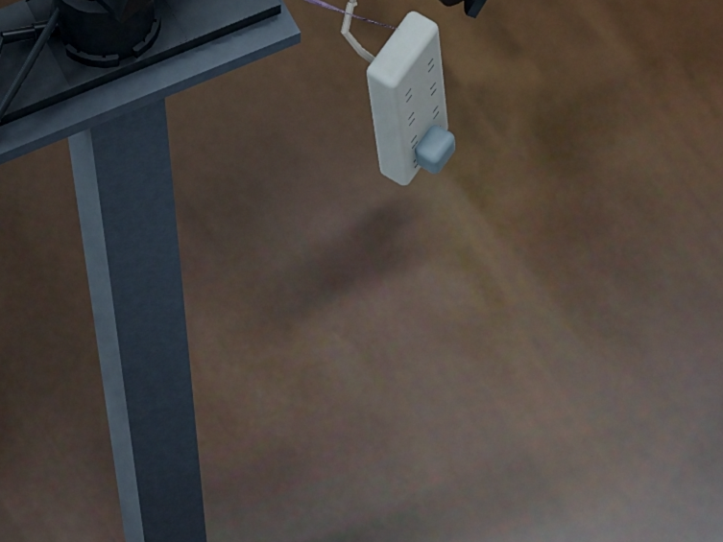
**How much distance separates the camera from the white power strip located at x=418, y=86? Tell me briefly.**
Measured from the camera, the white power strip located at x=418, y=86 is 3.13 m away.

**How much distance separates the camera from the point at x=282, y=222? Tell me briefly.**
The range from the camera to the point at x=282, y=222 is 3.35 m.

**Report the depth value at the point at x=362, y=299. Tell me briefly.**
The point at x=362, y=299 is at a depth of 3.31 m.

